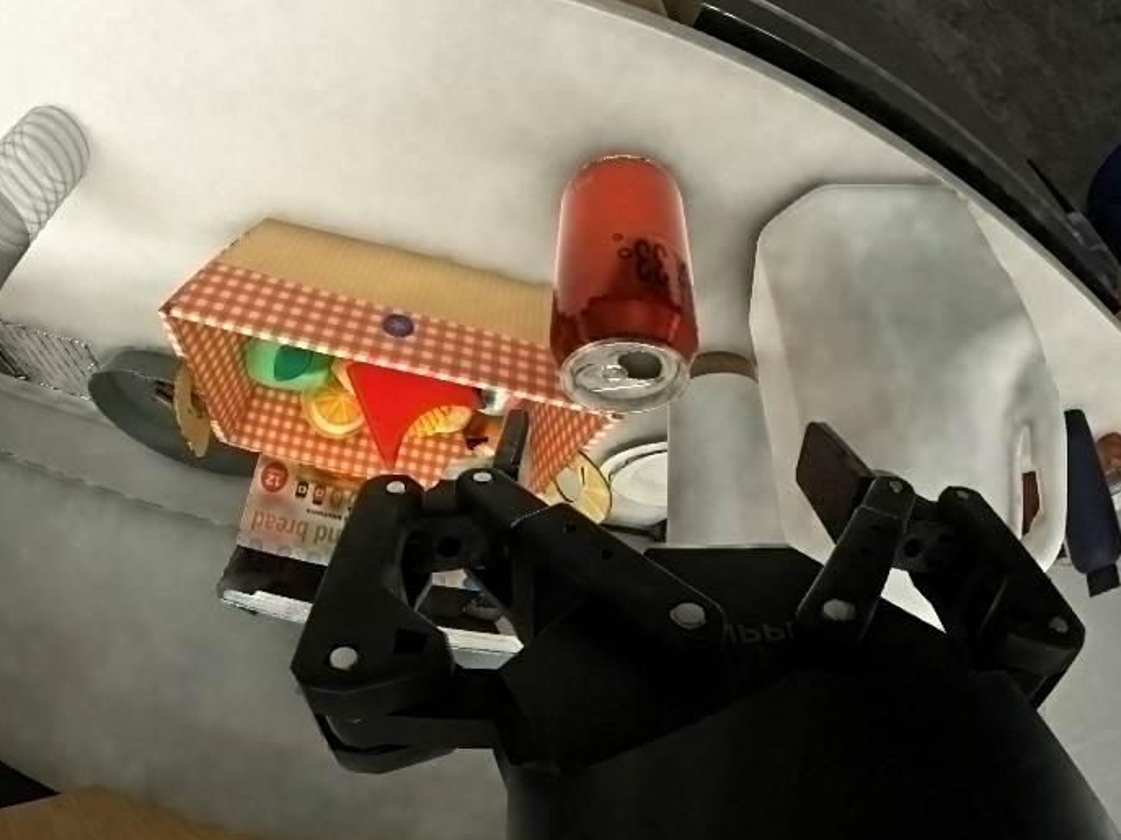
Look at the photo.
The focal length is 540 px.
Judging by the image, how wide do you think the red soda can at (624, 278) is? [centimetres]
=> approximately 6.1 centimetres
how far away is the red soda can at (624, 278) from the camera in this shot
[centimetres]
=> approximately 21.0 centimetres
